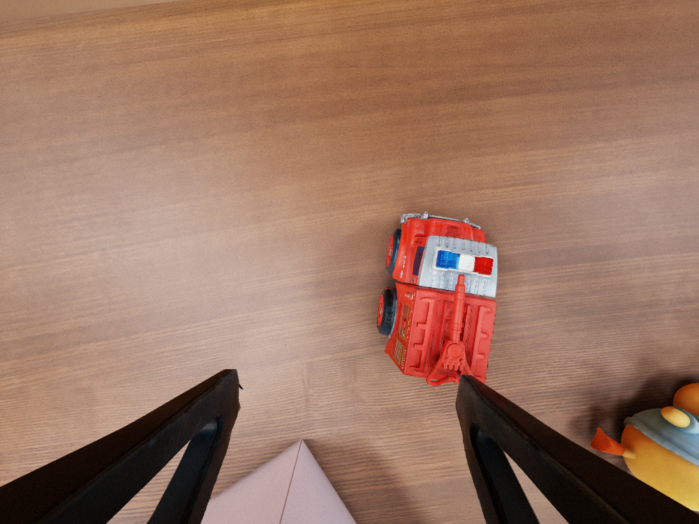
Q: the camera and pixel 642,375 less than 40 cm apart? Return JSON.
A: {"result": true}
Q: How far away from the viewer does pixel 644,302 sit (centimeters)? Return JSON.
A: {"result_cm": 20.8}
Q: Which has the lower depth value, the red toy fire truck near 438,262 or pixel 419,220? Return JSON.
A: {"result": "red toy fire truck near 438,262"}
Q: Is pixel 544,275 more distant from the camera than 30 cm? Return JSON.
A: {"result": false}
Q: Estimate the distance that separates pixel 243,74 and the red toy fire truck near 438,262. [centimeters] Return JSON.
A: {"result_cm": 20.7}
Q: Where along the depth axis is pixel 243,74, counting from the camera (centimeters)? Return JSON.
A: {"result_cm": 20.9}
